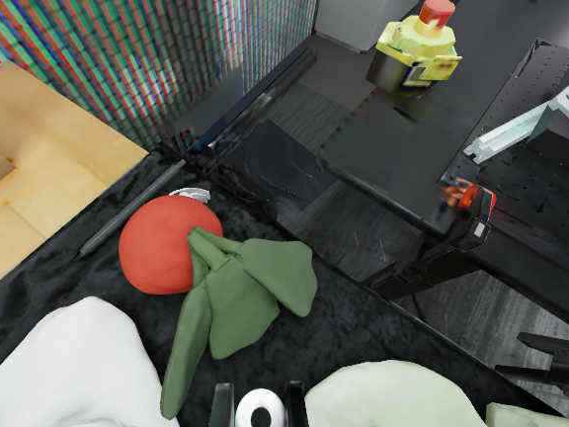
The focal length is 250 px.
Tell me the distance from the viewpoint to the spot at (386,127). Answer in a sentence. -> The spot at (386,127) sits about 39.8 cm away.
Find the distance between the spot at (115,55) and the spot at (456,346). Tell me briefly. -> 96.3 cm
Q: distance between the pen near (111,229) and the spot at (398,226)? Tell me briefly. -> Roughly 129.9 cm in a straight line.
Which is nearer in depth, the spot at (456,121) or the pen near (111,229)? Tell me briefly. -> the pen near (111,229)
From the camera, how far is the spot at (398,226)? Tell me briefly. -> About 130.9 cm.
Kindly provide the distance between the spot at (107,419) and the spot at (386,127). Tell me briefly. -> Approximately 44.4 cm.
